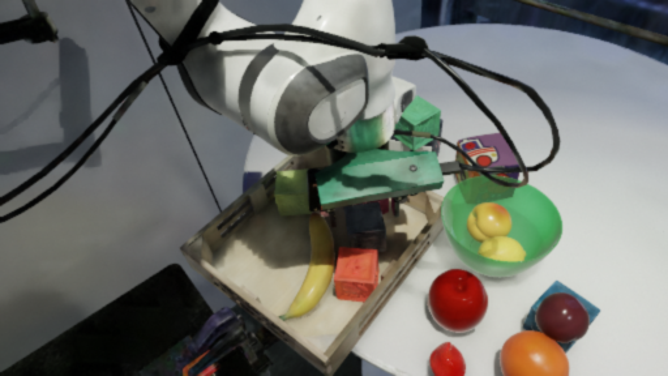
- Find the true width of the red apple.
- 7.1 centimeters, roughly.
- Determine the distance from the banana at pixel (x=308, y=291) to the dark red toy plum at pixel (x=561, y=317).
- Just about 30.2 centimeters.
